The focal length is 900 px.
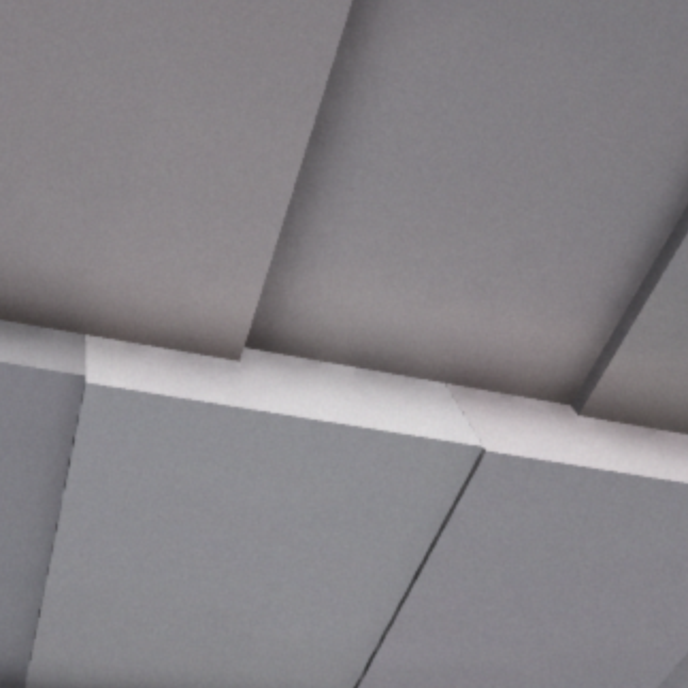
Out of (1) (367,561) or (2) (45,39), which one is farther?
(1) (367,561)

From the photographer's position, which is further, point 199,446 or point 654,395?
point 654,395

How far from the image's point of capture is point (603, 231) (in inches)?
4.00

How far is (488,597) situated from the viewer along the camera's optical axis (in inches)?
4.17

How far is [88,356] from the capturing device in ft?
0.279

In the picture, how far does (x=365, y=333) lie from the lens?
3.96 inches

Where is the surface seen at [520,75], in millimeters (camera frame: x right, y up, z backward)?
(15, 23, -92)

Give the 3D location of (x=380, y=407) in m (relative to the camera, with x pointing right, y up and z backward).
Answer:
(0.003, -0.007, -0.096)

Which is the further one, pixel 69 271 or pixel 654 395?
pixel 654 395

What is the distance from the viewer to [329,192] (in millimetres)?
92

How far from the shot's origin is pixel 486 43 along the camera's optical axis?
0.294 feet

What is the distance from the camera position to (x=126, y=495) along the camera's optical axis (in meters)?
0.088

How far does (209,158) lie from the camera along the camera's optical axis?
8.4 cm

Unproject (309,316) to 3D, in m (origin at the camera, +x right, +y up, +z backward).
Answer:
(-0.004, 0.003, -0.098)

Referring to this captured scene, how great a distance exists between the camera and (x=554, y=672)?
11.6 cm

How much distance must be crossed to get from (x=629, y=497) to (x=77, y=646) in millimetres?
64

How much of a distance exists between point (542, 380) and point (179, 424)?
0.045 m

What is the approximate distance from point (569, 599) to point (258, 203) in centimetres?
6.0

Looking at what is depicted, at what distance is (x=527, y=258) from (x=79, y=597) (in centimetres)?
5.9

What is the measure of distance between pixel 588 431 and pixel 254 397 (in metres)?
0.041
